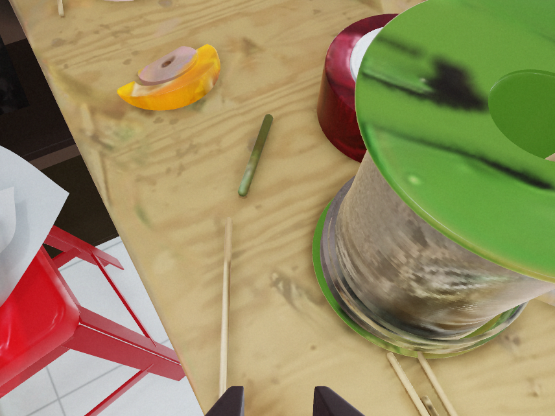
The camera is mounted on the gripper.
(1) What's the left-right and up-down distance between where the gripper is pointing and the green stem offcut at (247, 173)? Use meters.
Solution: 0.010 metres left, 0.035 metres up
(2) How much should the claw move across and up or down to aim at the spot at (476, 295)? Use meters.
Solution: 0.066 metres right, 0.007 metres up
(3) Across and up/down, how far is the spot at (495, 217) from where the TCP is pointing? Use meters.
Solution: 0.052 metres right, 0.038 metres up
